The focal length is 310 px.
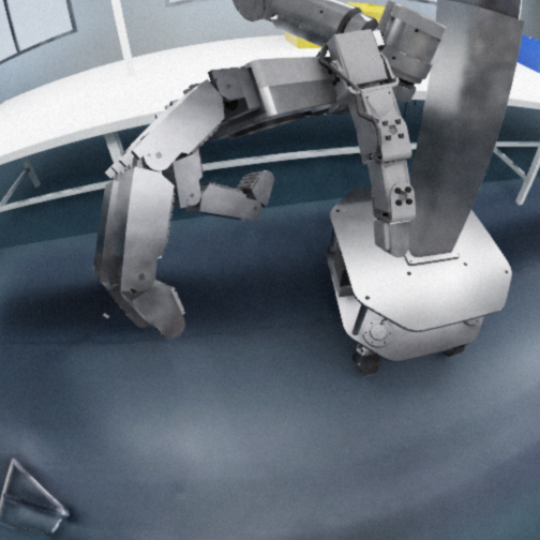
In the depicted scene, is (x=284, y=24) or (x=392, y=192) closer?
(x=392, y=192)

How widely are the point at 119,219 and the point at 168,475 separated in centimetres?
100.0

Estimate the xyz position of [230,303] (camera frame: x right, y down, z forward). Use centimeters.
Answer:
(-15.4, 13.5, 123.6)

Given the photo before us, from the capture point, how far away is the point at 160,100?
2.709ft

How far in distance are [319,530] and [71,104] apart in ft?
5.707

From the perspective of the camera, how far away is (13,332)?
3.716ft

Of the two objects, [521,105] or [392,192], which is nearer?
[392,192]

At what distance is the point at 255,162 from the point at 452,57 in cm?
125.3

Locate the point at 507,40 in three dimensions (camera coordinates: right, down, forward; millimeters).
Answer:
(443, -395, 339)

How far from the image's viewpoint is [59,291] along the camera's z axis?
1292 mm

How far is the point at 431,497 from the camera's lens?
71.0cm

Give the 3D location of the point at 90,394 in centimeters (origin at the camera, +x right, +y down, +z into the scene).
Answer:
(-65.8, 48.8, 98.1)

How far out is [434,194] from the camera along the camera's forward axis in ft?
2.057

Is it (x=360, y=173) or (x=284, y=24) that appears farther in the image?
(x=360, y=173)

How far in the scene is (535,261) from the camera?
1233mm

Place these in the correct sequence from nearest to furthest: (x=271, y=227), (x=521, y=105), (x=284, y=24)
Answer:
(x=284, y=24)
(x=521, y=105)
(x=271, y=227)

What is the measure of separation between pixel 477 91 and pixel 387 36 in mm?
315

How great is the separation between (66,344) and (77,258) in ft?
1.690

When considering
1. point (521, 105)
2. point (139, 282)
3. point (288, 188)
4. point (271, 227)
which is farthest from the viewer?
point (288, 188)

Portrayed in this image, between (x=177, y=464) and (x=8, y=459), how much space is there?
0.726 meters

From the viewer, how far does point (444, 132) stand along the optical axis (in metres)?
0.529

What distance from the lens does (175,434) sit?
90.7 cm

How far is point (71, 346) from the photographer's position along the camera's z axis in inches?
43.61
